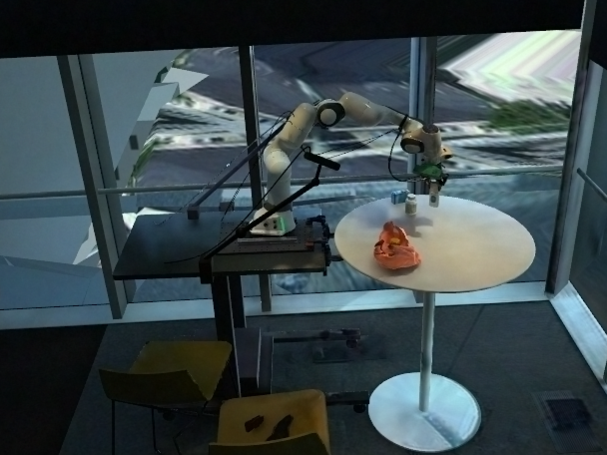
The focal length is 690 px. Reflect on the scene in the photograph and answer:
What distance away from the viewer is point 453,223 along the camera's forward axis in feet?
10.780

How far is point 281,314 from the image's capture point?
4.499 metres

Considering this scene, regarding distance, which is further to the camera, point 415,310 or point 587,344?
point 415,310

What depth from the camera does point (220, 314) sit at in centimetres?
333.4

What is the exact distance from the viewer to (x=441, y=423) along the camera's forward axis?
11.683ft

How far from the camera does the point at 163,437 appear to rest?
11.758 ft

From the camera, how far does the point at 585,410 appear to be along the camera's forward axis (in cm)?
361.3

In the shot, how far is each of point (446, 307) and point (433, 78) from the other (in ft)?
5.020

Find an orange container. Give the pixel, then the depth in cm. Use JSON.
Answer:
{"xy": [403, 258], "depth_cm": 286.5}

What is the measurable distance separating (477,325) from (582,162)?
3.902 feet

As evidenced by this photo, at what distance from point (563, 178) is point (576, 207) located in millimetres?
299

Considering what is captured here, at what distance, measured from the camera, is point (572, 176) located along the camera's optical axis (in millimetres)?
4099

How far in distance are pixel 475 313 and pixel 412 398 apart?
36.80 inches

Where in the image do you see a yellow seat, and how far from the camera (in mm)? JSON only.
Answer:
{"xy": [177, 384], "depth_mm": 2636}

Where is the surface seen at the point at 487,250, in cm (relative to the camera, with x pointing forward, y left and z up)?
(304.6, -81.9, -10.4)

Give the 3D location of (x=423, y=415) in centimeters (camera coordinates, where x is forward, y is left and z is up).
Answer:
(361.5, -63.5, -99.3)

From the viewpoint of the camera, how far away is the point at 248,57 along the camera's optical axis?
3731 millimetres

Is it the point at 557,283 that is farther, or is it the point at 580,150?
the point at 557,283

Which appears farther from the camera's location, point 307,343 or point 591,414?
point 307,343
